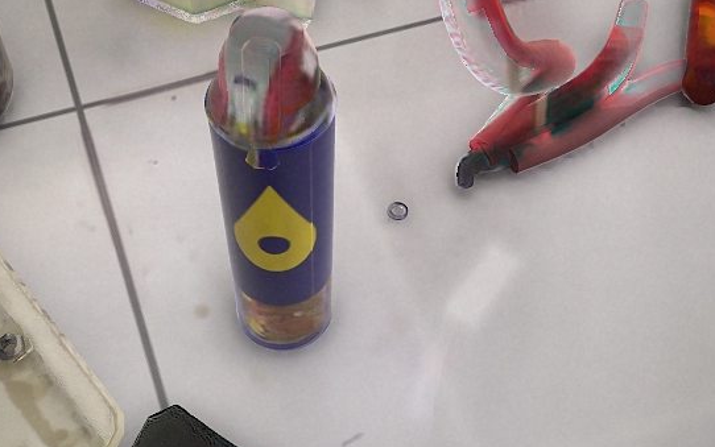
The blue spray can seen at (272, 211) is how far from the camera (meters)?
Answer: 0.362 m
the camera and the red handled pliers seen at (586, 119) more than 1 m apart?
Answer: No
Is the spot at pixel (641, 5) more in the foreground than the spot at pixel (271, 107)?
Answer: No
